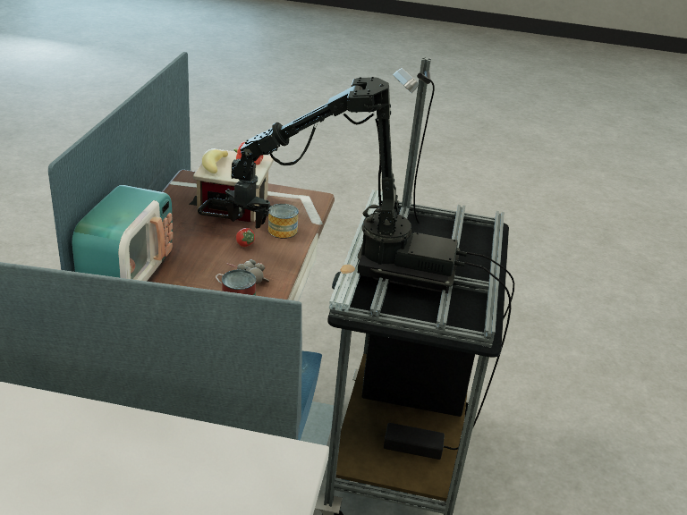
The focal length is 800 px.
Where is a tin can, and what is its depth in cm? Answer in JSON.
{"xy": [288, 215], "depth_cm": 175.3}
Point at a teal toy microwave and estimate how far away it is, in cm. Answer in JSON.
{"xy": [139, 246], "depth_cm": 153.9}
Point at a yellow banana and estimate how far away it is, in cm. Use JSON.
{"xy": [209, 166], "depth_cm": 176.8}
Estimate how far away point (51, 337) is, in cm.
148.6
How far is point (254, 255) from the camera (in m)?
1.70
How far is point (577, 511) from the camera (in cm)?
203.5
